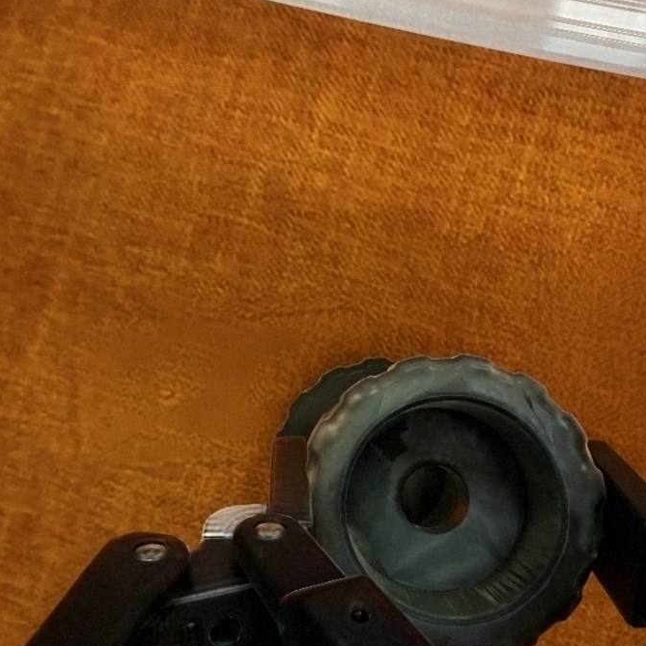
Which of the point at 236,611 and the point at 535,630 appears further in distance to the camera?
the point at 535,630

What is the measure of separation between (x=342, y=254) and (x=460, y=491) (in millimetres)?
91

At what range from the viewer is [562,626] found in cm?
21.7

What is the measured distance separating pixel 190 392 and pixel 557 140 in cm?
13.9

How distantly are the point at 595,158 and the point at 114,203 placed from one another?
15.2 centimetres

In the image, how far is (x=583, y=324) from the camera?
23.2 centimetres

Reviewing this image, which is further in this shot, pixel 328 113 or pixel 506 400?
pixel 328 113

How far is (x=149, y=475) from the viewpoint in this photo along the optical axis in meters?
0.220

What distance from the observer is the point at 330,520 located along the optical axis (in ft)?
0.454

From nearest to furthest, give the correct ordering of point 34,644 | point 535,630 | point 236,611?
point 34,644 < point 236,611 < point 535,630

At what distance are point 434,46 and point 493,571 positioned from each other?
0.539 ft

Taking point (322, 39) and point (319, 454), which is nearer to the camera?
point (319, 454)

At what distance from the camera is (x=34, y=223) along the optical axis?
233 millimetres

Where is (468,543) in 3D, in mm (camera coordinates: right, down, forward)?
(31, 47, 158)

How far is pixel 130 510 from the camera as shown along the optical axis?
0.218 m

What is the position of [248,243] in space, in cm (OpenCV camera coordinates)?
(-2.3, -2.5, 23.2)

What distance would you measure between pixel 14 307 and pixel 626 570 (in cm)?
18.5

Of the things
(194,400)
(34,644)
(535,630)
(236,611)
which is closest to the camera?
(34,644)

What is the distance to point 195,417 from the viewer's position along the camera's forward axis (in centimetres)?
22.3

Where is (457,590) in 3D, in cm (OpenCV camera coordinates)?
(2.8, 5.7, 15.6)

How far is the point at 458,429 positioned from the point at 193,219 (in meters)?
0.114

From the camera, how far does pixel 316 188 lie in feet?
0.771

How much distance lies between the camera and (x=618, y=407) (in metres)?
0.228
